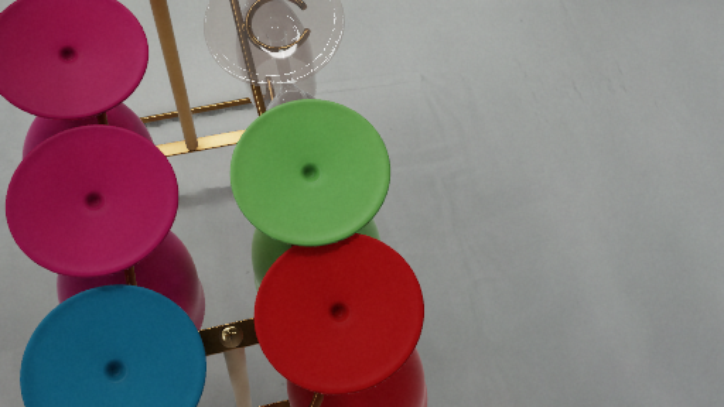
How distant is the gold wine glass rack at (166,33) from the red wine glass at (316,339)? Round it. Tell me briefly.
=> ~26 centimetres
I'm trying to tell which is farther from the camera, the gold wine glass rack at (166,33) or the red wine glass at (316,339). Tell me briefly.
=> The gold wine glass rack, it's more distant.
Is the green wine glass at (333,197) more in the foreground than the spot at pixel (683,105)?
=> Yes.
